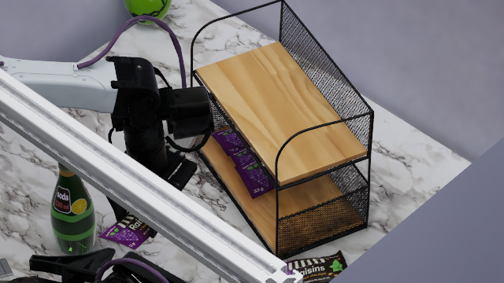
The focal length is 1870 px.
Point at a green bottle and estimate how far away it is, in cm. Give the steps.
Pixel: (70, 229)
Endpoints: (50, 212), (95, 212)
Size in pixels = 95 - 50 = 45 px
True size: about 6.8 cm
Depth = focal length * true size / size in pixels = 1870 * 6.8 / 45 = 282.6 cm
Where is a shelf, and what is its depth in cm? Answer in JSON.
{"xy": [273, 118], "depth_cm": 287.3}
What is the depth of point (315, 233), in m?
2.888
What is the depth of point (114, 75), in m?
2.565
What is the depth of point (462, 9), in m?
2.870
